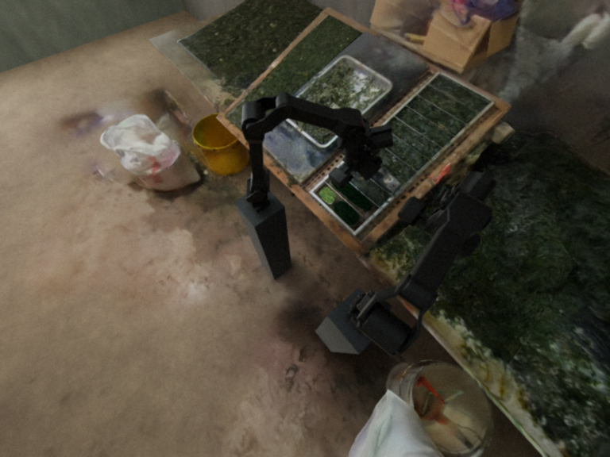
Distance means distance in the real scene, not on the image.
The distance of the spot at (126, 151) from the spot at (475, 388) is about 2.191 m.
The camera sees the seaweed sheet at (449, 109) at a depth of 0.929 m.
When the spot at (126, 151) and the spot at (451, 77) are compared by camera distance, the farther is the spot at (126, 151).
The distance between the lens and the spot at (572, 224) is 0.859 m.
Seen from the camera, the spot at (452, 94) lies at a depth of 0.943 m.
